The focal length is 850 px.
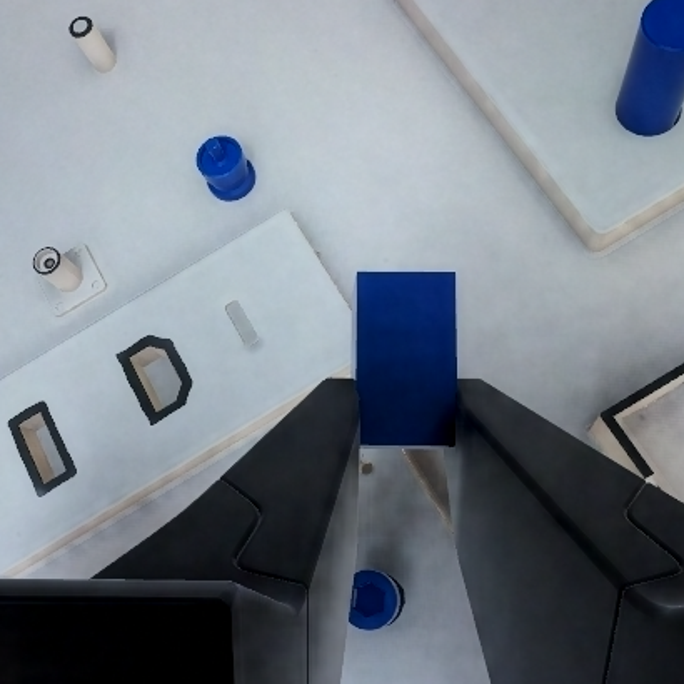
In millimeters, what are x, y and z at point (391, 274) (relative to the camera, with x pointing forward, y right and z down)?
(102, 6, -8)

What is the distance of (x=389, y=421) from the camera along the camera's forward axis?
10.0cm

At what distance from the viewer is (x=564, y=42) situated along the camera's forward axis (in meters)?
0.24

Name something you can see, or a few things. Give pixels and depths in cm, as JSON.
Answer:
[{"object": "blue upright cylinder", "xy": [668, 19], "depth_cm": 19.3}, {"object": "small blue cylinder", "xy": [229, 164], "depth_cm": 24.1}]

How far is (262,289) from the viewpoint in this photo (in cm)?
23.3

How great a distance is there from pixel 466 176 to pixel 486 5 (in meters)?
0.05

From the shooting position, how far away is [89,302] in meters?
0.25

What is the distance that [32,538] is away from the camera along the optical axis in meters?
0.22

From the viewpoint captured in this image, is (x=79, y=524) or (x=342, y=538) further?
(x=79, y=524)

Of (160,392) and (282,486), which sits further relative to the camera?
(160,392)

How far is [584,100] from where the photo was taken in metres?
0.23

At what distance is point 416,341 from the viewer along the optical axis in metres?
0.10

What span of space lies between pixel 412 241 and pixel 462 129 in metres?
0.04

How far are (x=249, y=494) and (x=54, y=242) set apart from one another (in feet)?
0.68

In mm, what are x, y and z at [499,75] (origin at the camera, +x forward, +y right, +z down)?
(236, 44, -74)

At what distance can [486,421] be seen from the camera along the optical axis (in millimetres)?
90

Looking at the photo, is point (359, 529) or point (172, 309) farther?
point (172, 309)

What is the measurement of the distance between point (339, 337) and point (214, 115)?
0.09 meters
